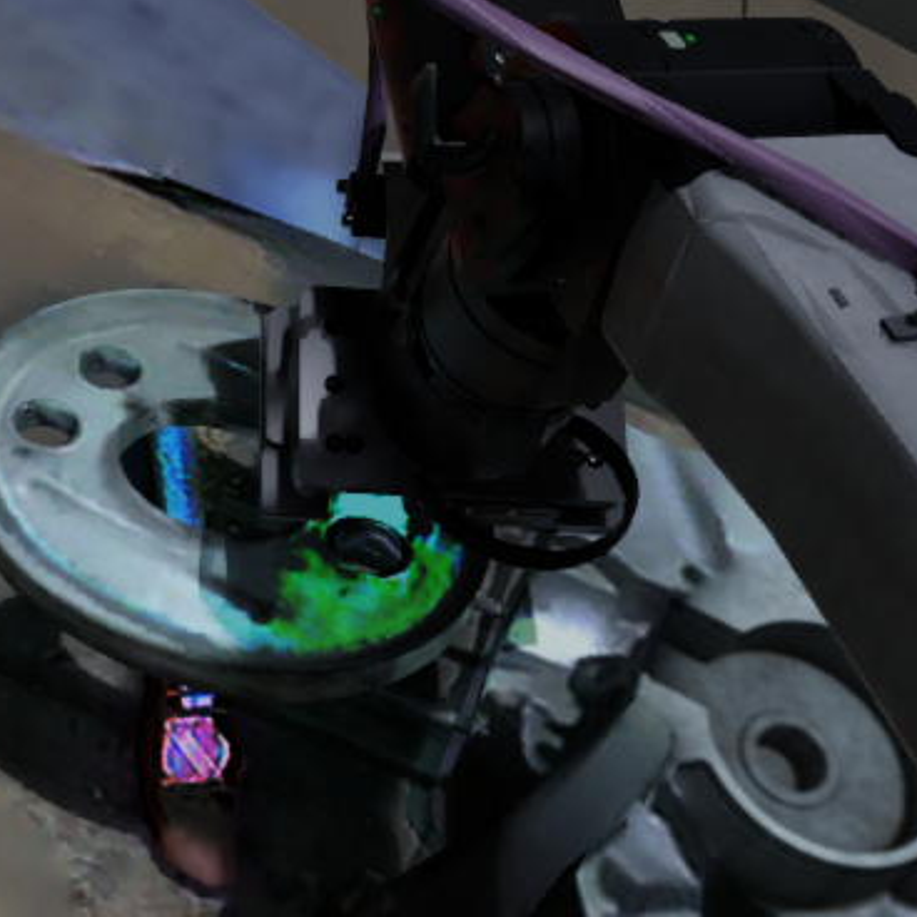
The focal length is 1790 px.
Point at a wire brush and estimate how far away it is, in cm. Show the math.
Pixel: (200, 833)
Edges: (137, 778), (238, 787)
Size in pixels = √((238 - 137)² + (787 - 778)²) = 101 px
Actual size ≈ 3.8 cm
Depth = focal length × actual size / size in pixels = 1790 × 3.8 / 101 = 67.3 cm
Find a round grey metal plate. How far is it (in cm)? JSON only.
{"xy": [185, 576], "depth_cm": 58.7}
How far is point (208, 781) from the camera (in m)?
0.673
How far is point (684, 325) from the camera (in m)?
0.359
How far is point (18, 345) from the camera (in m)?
0.648
